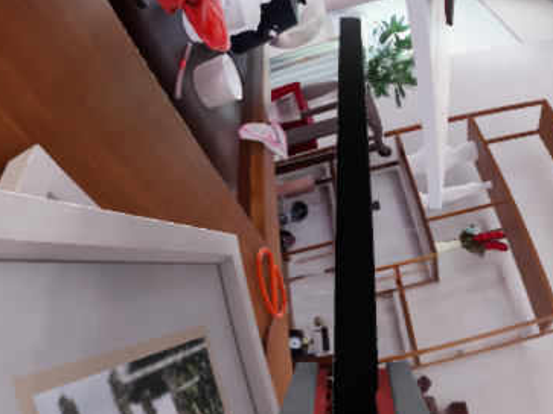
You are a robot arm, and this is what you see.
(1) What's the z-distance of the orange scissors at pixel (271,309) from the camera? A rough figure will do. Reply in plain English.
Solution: Measured from the camera, the orange scissors at pixel (271,309) is 19 in away.
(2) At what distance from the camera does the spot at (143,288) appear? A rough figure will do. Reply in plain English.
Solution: The spot at (143,288) appears at a camera distance of 8 in.
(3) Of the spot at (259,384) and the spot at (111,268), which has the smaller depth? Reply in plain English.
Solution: Comparing the spot at (259,384) and the spot at (111,268), the smaller distance from the camera belongs to the spot at (111,268).
